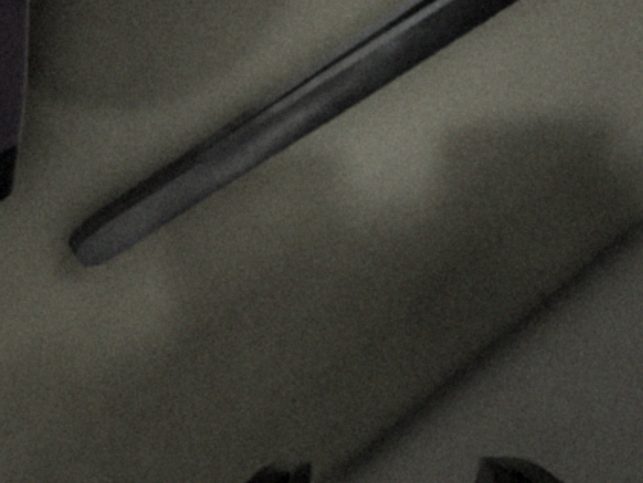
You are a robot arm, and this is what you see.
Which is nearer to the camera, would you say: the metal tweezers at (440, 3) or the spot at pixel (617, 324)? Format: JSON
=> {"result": "metal tweezers at (440, 3)"}
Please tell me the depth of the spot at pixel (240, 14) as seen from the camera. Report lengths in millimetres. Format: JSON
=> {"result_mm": 169}
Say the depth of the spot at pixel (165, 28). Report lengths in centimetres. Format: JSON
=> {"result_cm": 16.4}
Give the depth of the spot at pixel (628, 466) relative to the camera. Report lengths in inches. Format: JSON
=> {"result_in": 8.9}
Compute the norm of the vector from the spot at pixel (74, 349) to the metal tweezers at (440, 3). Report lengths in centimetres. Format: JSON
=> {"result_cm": 8.3}
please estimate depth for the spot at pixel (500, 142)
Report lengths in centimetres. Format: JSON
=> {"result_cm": 21.3}
